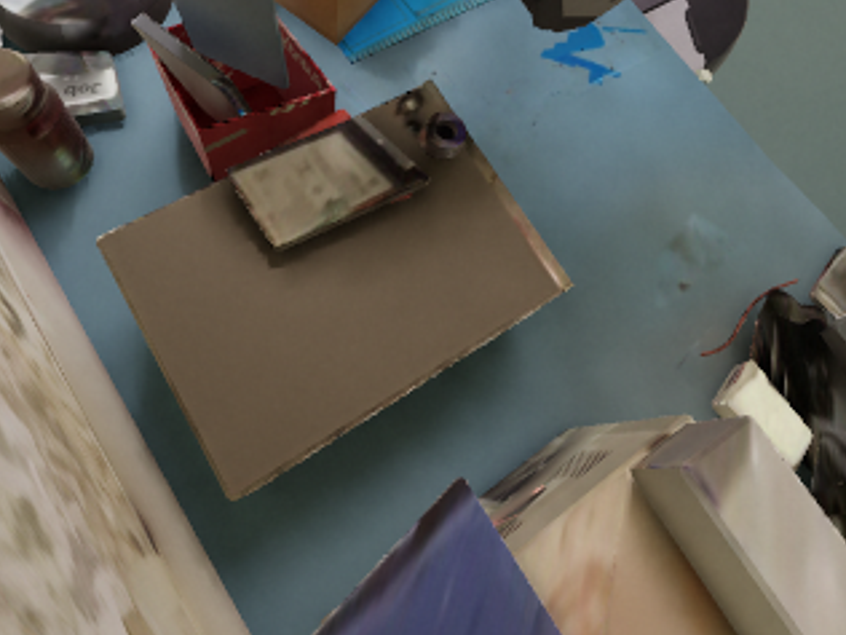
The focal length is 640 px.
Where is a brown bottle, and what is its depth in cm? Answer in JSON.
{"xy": [62, 162], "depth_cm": 51.8}
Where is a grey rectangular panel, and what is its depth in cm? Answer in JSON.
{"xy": [234, 17], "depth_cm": 41.9}
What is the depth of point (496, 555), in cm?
32.9
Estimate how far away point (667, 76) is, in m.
0.693
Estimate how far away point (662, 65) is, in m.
0.697
